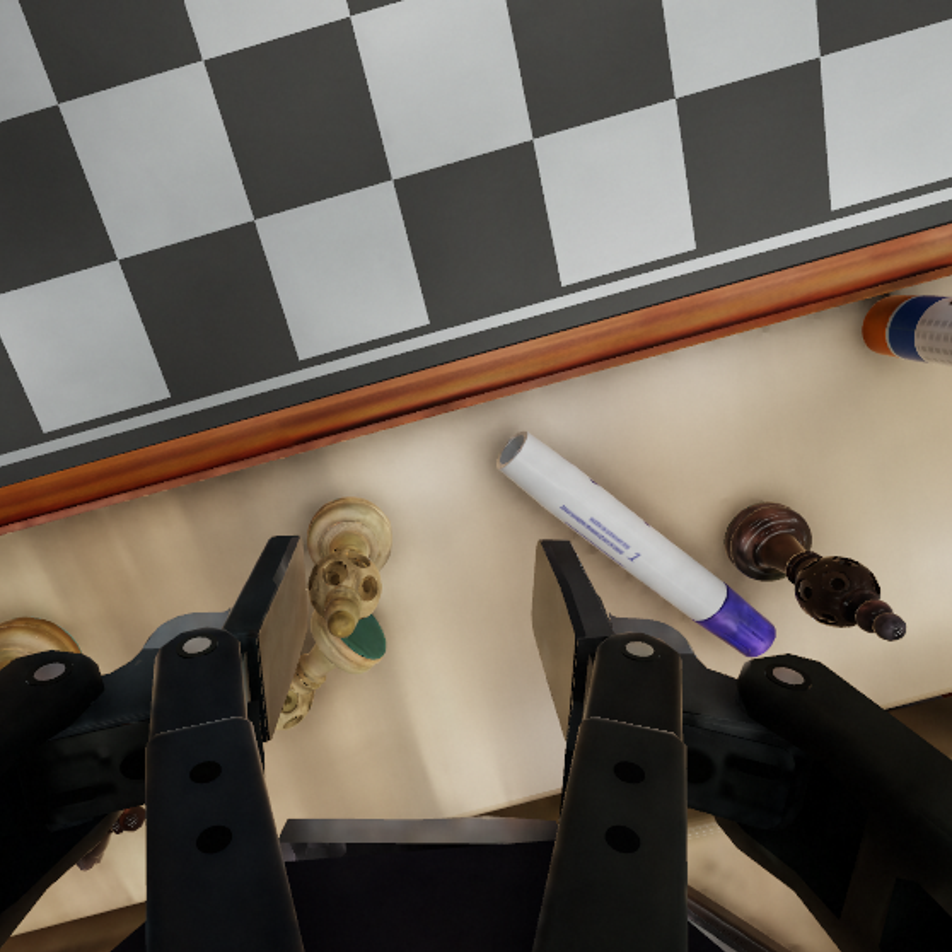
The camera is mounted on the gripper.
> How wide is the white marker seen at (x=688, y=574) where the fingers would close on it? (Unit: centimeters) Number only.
1.7
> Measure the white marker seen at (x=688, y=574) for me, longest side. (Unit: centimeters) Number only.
9.2
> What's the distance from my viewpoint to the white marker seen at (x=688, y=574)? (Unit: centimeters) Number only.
23.5
